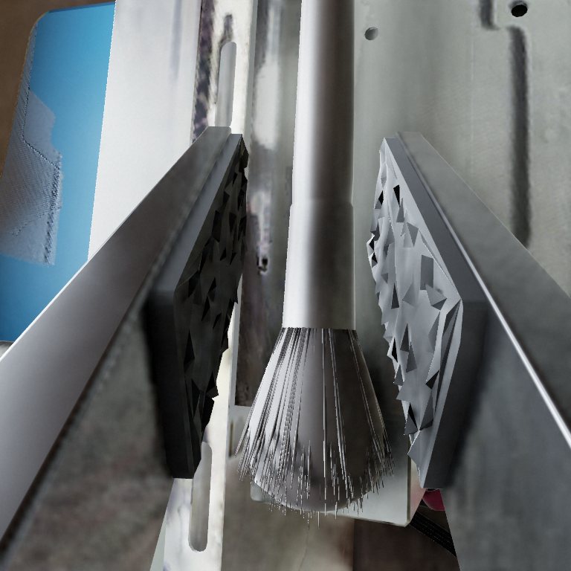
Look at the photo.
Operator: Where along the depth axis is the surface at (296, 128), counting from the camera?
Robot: 104 millimetres
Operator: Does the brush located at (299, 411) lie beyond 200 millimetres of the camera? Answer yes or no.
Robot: no
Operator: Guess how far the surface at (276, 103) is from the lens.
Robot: 129 millimetres
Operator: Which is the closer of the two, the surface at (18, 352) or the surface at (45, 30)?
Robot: the surface at (18, 352)
